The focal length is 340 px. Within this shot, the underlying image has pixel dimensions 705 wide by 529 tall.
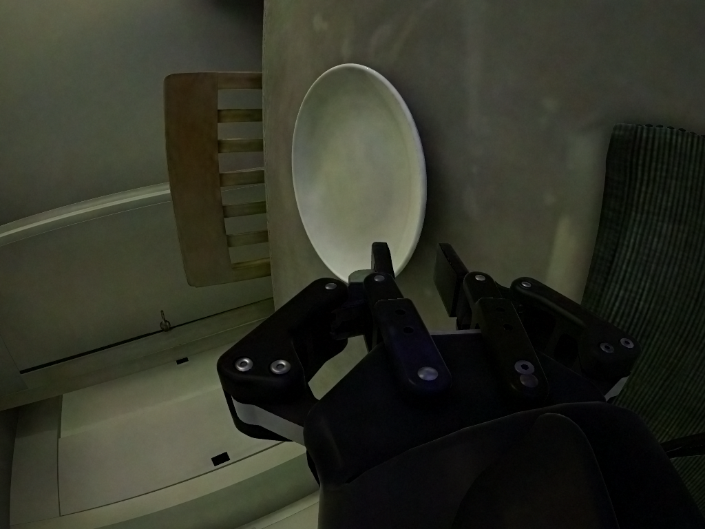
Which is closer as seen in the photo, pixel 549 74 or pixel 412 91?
pixel 549 74

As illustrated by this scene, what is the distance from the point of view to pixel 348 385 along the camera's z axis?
0.081m

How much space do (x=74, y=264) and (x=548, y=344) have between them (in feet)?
6.665

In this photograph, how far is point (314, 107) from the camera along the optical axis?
1.007ft

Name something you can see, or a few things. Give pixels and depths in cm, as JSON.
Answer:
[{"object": "chair", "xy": [193, 209], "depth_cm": 59.7}, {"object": "white plate", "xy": [358, 113], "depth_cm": 26.9}]

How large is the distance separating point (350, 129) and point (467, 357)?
243 mm

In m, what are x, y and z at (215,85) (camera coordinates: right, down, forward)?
(-0.240, -0.312, 0.507)

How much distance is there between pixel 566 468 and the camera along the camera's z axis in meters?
0.028

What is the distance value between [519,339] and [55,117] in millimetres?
2029

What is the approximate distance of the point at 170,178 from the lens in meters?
0.557

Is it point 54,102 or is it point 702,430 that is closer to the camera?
point 702,430

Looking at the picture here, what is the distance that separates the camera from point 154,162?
1581 millimetres

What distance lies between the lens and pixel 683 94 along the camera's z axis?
88 millimetres

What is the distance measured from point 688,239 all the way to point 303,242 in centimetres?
40.6

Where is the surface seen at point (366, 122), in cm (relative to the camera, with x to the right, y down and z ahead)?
(1.2, -11.6, 26.4)

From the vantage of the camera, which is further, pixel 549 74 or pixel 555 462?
pixel 549 74

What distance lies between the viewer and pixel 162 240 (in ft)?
5.532

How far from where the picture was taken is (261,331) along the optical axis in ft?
0.317
